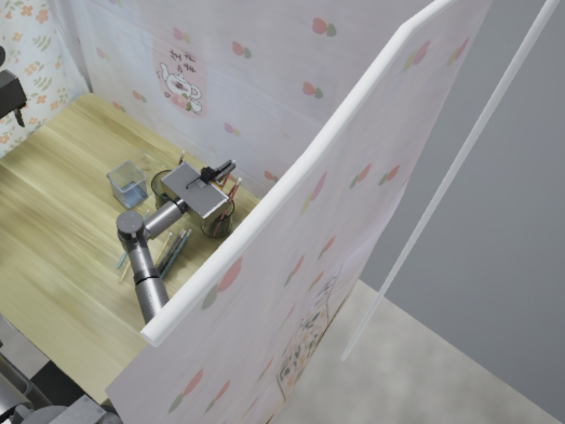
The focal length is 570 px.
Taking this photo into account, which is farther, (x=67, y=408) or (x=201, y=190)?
(x=201, y=190)

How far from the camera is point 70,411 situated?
0.735 meters

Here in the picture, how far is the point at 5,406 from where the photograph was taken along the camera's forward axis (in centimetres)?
74.6

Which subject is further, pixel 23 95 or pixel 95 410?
pixel 23 95

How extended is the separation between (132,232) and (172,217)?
0.133 metres

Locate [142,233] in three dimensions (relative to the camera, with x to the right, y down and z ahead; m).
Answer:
(-0.304, 0.045, 1.231)

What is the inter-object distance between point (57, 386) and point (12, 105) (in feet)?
3.388

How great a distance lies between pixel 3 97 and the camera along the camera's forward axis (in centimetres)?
138.5

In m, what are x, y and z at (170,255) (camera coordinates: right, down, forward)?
(-0.297, 0.114, 1.500)

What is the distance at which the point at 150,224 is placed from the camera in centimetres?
129.0

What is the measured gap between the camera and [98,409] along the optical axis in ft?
2.469

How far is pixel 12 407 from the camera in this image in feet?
2.457

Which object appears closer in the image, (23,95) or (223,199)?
(223,199)

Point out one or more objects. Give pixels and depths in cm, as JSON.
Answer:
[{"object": "transparent square pen holder", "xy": [125, 174], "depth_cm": 156.7}]

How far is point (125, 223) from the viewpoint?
1210mm

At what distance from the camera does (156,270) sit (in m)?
1.201

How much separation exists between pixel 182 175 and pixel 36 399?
2.035 feet
